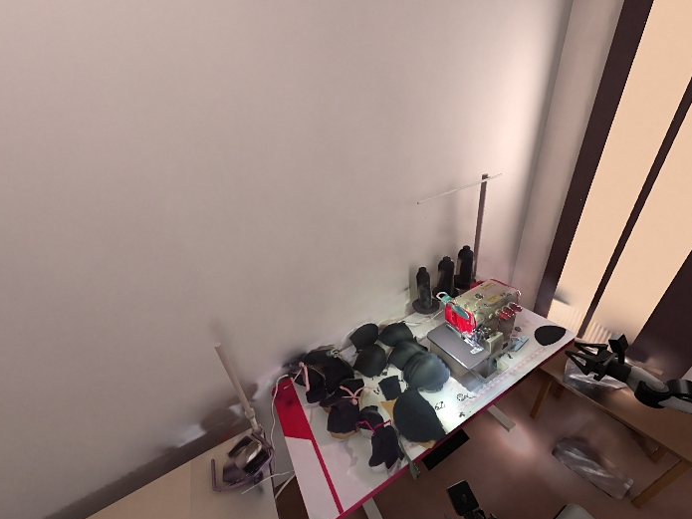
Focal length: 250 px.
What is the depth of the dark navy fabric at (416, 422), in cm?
86.9
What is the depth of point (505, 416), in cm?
154.4
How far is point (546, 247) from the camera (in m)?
1.464
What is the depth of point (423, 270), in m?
1.100
